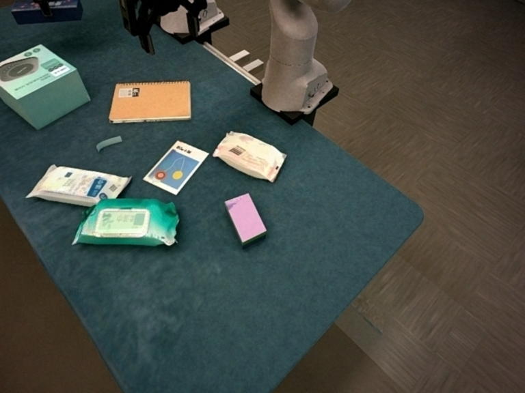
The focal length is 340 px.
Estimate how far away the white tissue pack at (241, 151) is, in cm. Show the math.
Actual size: about 16.6 cm
Edges: (220, 142), (279, 169)
Apparent size = sqrt((279 - 220)^2 + (169 - 142)^2) = 65 px
Distance from the camera = focal length * actual size / apparent size = 340 * 16.6 / 65 = 86.8 cm
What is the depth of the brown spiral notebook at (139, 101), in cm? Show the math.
Actual size: about 21.5 cm
Edges: (112, 103), (190, 99)
Apparent size = sqrt((190 - 112)^2 + (103 - 99)^2) = 78 px
Distance from the camera = focal length * actual size / apparent size = 340 * 21.5 / 78 = 93.7 cm
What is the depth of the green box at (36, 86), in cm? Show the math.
Actual size: about 20.7 cm
Edges: (6, 103), (72, 66)
Apparent size = sqrt((72 - 6)^2 + (103 - 66)^2) = 76 px
Distance from the camera = focal length * actual size / apparent size = 340 * 20.7 / 76 = 92.6 cm
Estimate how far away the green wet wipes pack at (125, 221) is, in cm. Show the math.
Actual size: about 20.1 cm
Edges: (82, 221), (178, 222)
Apparent size = sqrt((178 - 82)^2 + (222 - 221)^2) = 96 px
Distance from the camera = focal length * actual size / apparent size = 340 * 20.1 / 96 = 71.2 cm
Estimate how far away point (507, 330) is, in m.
1.39
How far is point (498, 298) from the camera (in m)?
1.47
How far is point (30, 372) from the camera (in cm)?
122.1
